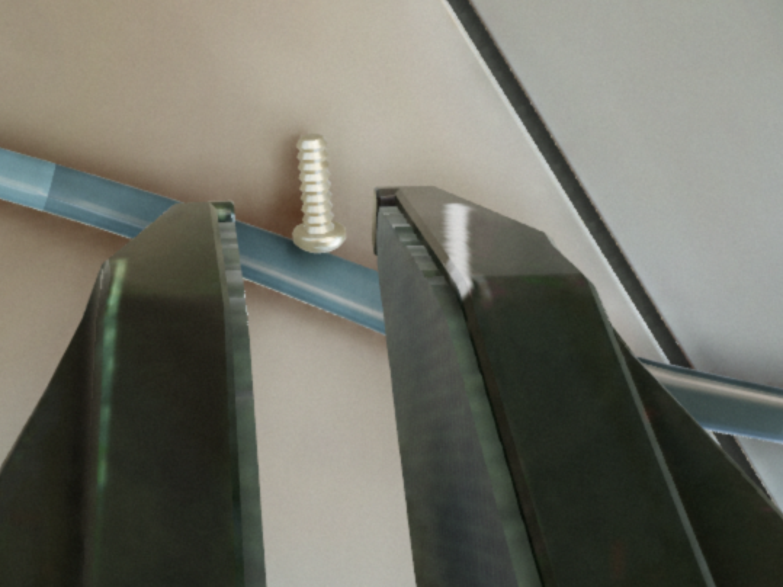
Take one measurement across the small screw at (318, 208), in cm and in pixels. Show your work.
True size ~ 1.0 cm
Edges: (318, 133), (318, 252)
Size in pixels = 252 - 133 = 119 px
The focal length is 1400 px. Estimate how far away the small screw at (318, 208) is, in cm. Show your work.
Depth = focal length * true size / size in pixels = 1400 * 1.0 / 119 = 11.8 cm
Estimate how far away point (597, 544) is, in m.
0.061
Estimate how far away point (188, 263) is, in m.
0.088
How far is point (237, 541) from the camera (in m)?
0.063
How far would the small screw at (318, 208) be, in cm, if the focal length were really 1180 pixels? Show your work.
Depth = focal length * true size / size in pixels = 1180 * 1.0 / 119 = 9.9 cm
